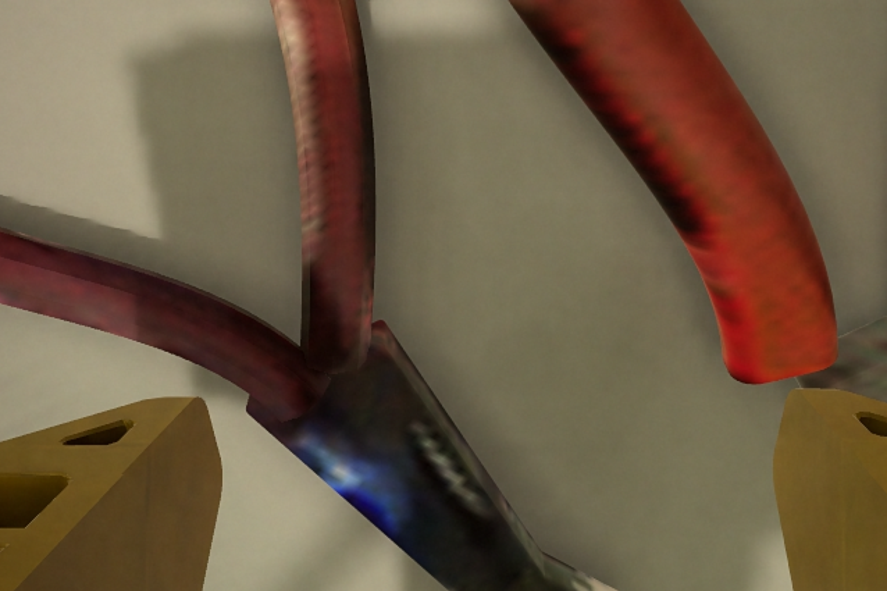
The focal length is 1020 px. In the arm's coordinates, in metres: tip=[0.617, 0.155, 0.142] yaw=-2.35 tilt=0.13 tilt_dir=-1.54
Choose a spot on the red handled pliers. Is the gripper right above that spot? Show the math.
Red handled pliers: pixel (370, 447)
Where the gripper would land: (474, 209)
Offset right in the picture ≈ -0.019 m
Offset up in the picture ≈ -0.040 m
Picture right, in the arm's axes = (cos(yaw), sin(yaw)) = (cos(-2.35), sin(-2.35)) = (-0.703, -0.711)
Picture up, in the arm's axes = (-sin(yaw), cos(yaw)) = (0.711, -0.703)
Move = offset right · picture right + offset up · picture up = -0.019 · (-0.703, -0.711) + (-0.040) · (0.711, -0.703) = (-0.015, 0.042) m
Target = tip + move = (0.617, 0.155) + (-0.015, 0.042) = (0.602, 0.197) m
Distance to move = √((-0.015)² + 0.042²) = 0.045 m
Lined up (within 0.02 m)? 0.045 ≥ 0.02, so no
